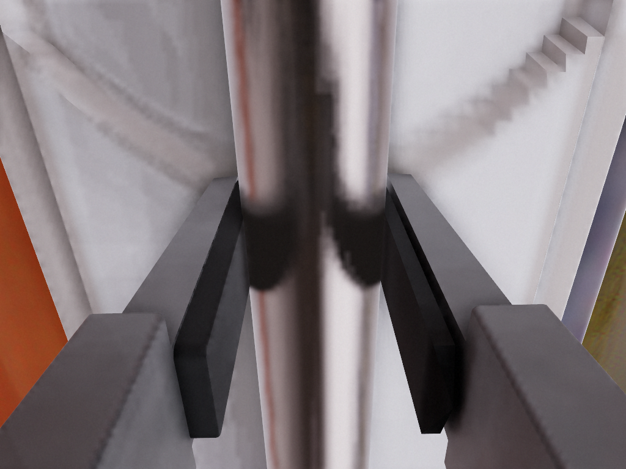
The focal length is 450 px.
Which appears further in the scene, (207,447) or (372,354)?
(207,447)

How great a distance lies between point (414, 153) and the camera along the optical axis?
0.263 ft

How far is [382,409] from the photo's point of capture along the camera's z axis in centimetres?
10.7

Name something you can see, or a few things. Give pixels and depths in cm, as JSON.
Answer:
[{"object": "long metal rod", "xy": [335, 105], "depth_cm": 5.2}]

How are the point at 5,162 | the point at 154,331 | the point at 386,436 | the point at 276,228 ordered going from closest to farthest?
the point at 154,331 → the point at 276,228 → the point at 5,162 → the point at 386,436

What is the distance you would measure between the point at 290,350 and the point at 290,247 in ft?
0.060

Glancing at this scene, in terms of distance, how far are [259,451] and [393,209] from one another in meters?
0.079

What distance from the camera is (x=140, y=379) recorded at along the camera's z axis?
34mm

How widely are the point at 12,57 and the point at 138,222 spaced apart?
0.105 feet

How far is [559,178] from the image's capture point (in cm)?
8.1

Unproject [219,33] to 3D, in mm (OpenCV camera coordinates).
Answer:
(-15, -32, 72)

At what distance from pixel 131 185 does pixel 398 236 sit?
48 mm

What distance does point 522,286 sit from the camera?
92mm

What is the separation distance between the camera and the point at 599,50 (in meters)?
0.071

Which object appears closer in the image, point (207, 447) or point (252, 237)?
point (252, 237)

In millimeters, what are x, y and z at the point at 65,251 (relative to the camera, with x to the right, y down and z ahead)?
(-51, 3, 92)

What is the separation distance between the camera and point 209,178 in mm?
80

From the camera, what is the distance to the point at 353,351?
7.1cm
